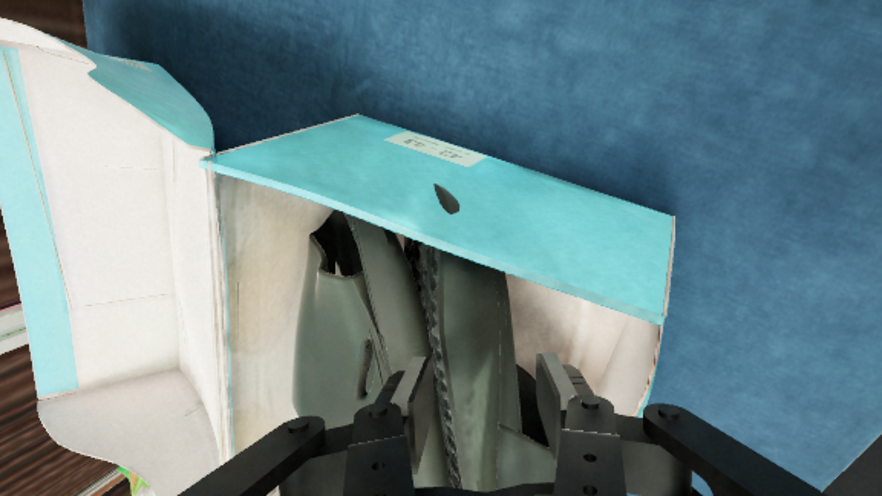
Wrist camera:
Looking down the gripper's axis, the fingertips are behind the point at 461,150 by ninety-three millimetres.
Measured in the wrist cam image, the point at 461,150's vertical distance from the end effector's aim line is ninety-five millimetres up.
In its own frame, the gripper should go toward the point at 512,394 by twelve millimetres right and twenty millimetres down.
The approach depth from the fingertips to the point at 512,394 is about thirty-three millimetres.
